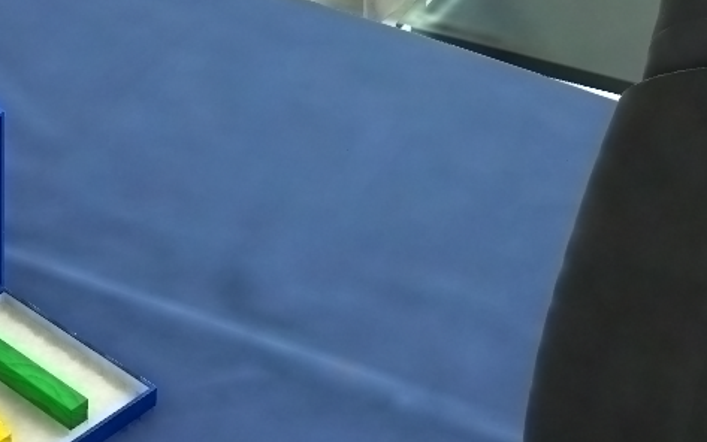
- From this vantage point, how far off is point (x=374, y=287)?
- about 83.7 cm
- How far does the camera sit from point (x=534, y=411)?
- about 46.9 cm
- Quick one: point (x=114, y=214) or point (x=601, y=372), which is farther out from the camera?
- point (x=114, y=214)
